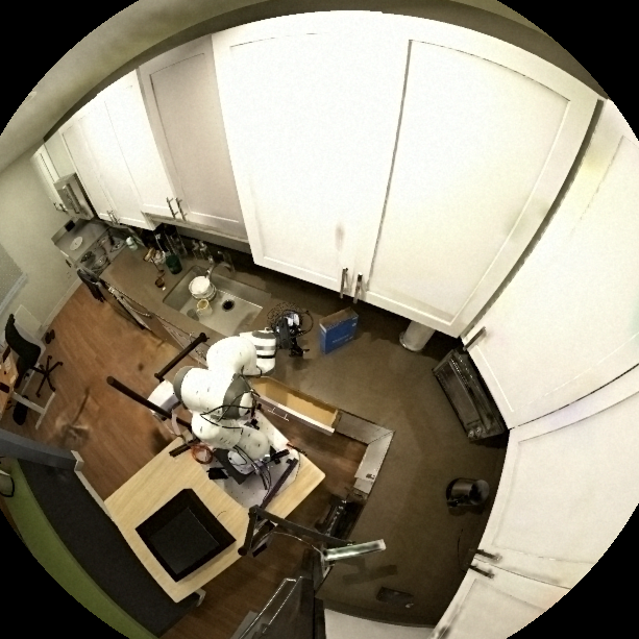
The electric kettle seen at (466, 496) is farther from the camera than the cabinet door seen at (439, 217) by 7 inches.
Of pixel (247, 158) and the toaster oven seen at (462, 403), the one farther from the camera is the toaster oven seen at (462, 403).
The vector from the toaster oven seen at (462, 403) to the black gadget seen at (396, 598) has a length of 40 inches.
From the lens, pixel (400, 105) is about 15 inches away.
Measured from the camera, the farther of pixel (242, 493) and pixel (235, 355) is pixel (242, 493).
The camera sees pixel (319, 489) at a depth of 66 inches.
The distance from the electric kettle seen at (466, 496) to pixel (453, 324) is 29 inches.
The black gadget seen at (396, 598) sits 23 inches from the camera.
